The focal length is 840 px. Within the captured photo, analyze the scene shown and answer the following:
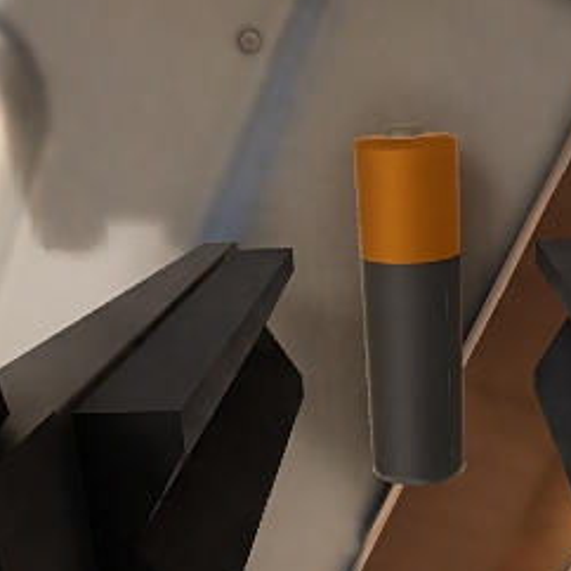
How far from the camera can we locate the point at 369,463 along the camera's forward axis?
0.427 ft

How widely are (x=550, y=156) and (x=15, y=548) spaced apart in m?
0.088

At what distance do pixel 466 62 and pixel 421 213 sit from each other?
0.023 m

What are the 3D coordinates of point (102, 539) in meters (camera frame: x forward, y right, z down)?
(0.062, -0.013, 0.018)

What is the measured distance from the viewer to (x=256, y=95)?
4.82 inches

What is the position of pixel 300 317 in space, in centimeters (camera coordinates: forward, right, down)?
(12.6, 0.3, 0.5)

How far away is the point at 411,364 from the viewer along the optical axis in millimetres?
112

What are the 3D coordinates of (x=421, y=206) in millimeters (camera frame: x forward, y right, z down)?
(107, 18, -10)

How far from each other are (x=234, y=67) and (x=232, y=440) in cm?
5.9

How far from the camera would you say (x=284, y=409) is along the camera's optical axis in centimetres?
10.3

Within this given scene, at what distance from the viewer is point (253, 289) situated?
91 mm

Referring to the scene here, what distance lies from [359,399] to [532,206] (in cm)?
3.9

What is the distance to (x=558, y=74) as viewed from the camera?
4.37 inches

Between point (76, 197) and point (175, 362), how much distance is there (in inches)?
2.69

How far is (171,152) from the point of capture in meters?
0.127

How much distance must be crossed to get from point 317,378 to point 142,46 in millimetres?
54

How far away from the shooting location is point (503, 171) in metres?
0.115

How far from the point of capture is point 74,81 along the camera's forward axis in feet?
0.416
